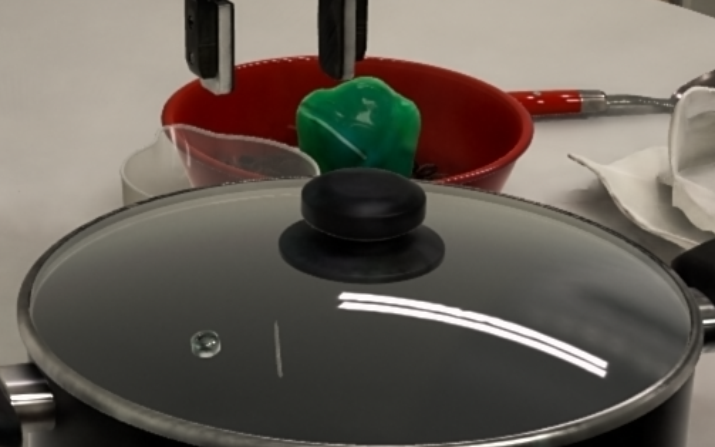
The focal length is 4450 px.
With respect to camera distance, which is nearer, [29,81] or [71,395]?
[71,395]

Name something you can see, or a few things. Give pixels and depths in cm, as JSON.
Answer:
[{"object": "glass pot lid", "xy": [429, 303], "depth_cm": 157.5}]

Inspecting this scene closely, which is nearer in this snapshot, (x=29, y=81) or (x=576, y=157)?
(x=576, y=157)

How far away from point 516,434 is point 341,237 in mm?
113

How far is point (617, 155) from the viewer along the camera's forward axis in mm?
2071

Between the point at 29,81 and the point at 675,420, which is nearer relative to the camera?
the point at 675,420

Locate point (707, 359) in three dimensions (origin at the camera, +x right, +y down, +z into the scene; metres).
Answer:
(0.146, 0.057, 1.861)

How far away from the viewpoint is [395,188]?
62.86 inches

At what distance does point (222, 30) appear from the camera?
1712 millimetres

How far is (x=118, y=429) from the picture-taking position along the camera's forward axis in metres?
1.542

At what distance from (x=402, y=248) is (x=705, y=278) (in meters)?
0.142

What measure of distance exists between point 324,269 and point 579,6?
69.7 cm

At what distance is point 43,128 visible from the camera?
2.078 m

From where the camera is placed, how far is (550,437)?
4.997 ft

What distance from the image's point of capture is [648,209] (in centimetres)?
197.3

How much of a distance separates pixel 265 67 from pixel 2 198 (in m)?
0.132

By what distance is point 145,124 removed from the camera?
2.088m

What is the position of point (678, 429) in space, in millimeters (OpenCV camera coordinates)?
(115, 74, 1591)
